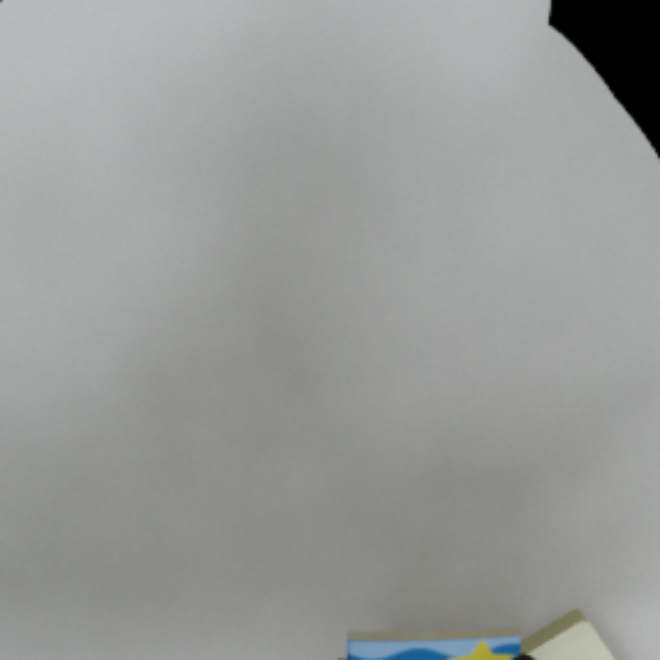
### How far apart are pixel (649, 35) and pixel (427, 644) in real space, point to point?
0.107 metres

### what depth is pixel (427, 644) at
0.104 metres

### Camera distance of pixel (524, 642)?
0.129 metres

